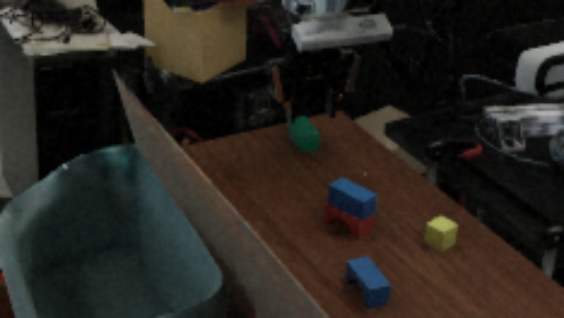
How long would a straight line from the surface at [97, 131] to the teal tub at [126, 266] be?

1.00 m.

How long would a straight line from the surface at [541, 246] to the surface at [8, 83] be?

1.61 m.

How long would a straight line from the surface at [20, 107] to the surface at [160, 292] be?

1.20 m.

